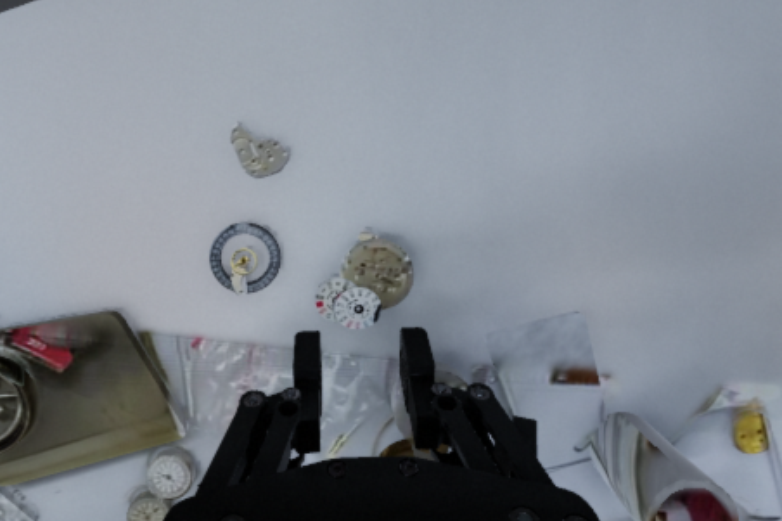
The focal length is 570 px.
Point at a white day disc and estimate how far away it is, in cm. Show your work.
Pixel: (357, 308)
Edges: (332, 308), (381, 308)
Apparent span = 381 - 332 = 49 px
Real span ≈ 1.8 cm
Distance = focal length · real span / apparent span = 570 · 1.8 / 49 = 20.9 cm
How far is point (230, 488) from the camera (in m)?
0.12
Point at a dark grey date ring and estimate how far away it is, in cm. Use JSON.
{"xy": [274, 263], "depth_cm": 20.5}
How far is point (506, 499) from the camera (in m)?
0.12
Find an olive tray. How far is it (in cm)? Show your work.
Pixel: (71, 404)
Edges: (34, 323), (73, 468)
Apparent span = √((73 - 34)² + (468 - 323)²) = 150 px
Real span ≈ 5.5 cm
Distance = focal length · real span / apparent span = 570 · 5.5 / 150 = 20.9 cm
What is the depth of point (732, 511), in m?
0.17
